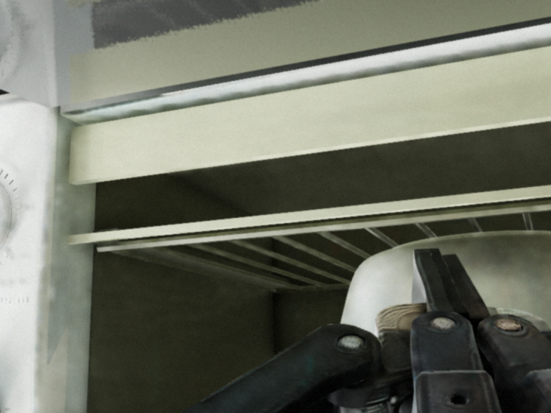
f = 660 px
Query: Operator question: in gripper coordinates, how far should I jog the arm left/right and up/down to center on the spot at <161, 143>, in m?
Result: It's 0.087 metres left and 0.019 metres up.
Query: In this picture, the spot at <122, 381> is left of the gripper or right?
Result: My answer: left.
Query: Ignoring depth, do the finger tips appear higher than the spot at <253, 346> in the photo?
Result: Yes.
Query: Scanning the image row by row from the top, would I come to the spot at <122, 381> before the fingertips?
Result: No.
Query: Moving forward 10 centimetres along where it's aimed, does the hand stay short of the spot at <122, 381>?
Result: No.
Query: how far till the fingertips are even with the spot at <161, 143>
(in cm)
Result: That'd be 8.3 centimetres.
